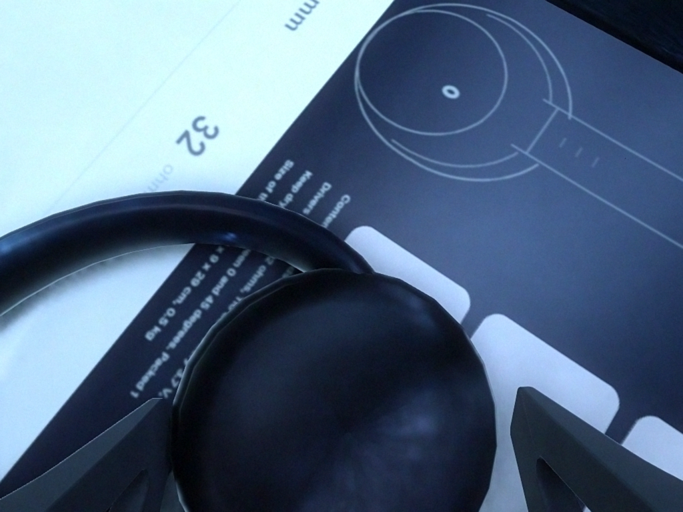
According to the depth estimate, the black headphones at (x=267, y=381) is 10.9 cm from the camera.
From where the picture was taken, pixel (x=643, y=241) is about 15.1 cm away.
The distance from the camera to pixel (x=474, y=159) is 16.0 cm.
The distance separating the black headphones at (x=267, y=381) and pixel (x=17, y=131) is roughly 13.0 cm.
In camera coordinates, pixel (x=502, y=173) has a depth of 15.8 cm.
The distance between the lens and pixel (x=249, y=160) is 16.1 cm.
